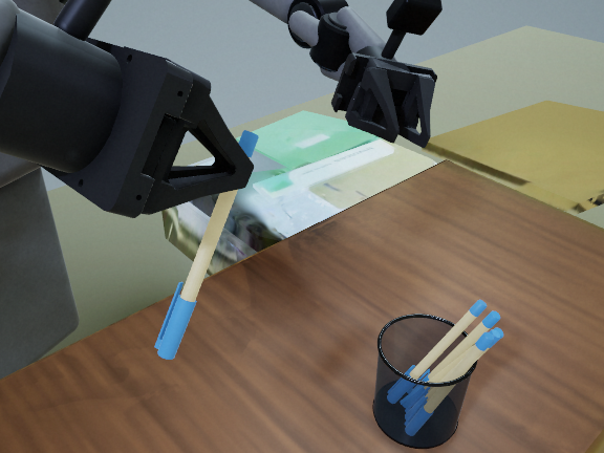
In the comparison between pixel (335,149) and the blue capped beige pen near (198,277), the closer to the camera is the blue capped beige pen near (198,277).
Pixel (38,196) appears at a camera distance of 729 mm.
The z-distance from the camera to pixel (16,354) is 769 mm.
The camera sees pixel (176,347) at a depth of 345 mm.
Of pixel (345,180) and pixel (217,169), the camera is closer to pixel (217,169).
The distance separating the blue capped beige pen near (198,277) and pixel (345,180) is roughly 706 mm.
